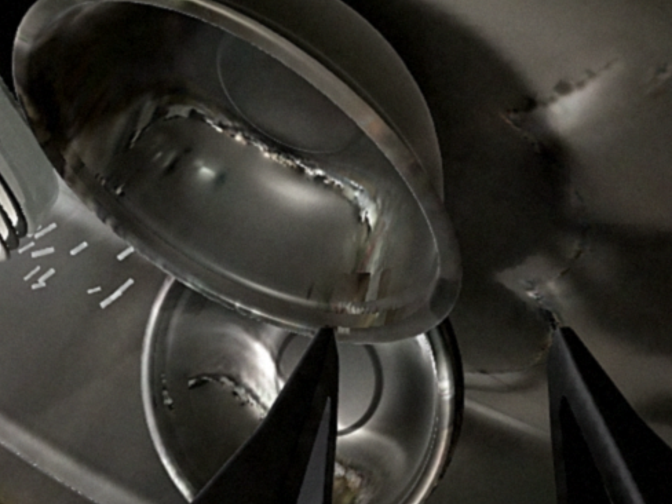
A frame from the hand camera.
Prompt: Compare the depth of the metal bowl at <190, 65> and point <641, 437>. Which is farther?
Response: metal bowl at <190, 65>

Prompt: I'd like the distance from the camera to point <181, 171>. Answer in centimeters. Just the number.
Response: 22.1

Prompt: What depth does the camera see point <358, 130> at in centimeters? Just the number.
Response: 18.5

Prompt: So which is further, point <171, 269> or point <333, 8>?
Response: point <171, 269>

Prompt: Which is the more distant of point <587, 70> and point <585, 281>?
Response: point <585, 281>

